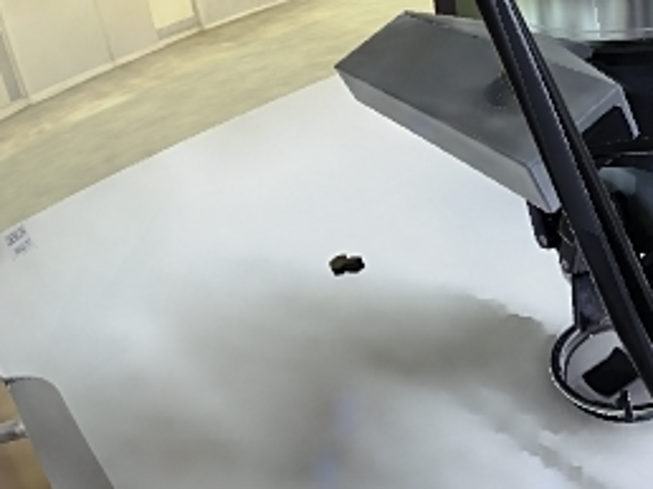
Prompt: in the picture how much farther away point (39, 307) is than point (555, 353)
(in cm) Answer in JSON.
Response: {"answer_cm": 20.8}

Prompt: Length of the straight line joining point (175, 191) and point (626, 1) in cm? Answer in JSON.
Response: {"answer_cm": 55.2}

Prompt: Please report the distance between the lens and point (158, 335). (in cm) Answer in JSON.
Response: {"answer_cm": 50.3}

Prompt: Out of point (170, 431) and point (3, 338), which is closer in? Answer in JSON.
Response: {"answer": "point (170, 431)"}

